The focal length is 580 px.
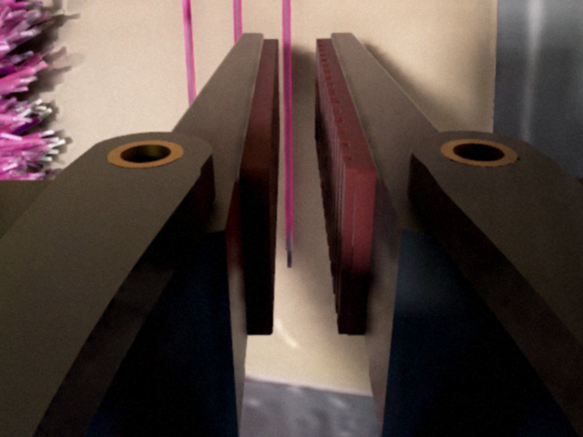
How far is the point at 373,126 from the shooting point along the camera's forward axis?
0.222 feet

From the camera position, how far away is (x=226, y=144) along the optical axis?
63 mm

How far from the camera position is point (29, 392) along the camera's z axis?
2.4 cm

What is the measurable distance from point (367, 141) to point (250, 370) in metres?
0.13

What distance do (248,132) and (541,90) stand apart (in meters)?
0.09

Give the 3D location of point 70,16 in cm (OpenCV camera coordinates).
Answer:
(-6.3, -5.8, 16.8)

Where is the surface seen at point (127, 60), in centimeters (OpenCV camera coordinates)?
(-4.6, -4.5, 16.5)

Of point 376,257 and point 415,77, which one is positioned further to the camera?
point 415,77

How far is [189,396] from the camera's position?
0.05 m

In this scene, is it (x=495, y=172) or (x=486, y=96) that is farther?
(x=486, y=96)

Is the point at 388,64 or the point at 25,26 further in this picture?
the point at 25,26

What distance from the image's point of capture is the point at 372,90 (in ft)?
0.27

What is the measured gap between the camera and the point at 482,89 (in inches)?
5.24

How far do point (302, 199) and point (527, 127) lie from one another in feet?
0.19

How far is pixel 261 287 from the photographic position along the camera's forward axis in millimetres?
65

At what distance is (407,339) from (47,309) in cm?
3.1

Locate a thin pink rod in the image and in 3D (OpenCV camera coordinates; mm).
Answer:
[191, 83], at (-27, -36, 156)

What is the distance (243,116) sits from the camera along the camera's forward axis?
7.1cm
